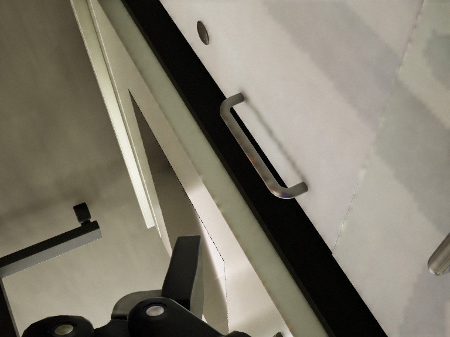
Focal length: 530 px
**Going by the picture from the wrist, should the gripper shift up or shift down to point at point (383,68)?
(1) down
(2) up**
2

**my fingertips and point (275,260): how far apart?
(1) 0.260 m
(2) 0.555 m**
1

**how much distance between gripper fingers and point (319,82)
(1) 0.092 m
(2) 0.295 m
(3) 0.165 m**
3

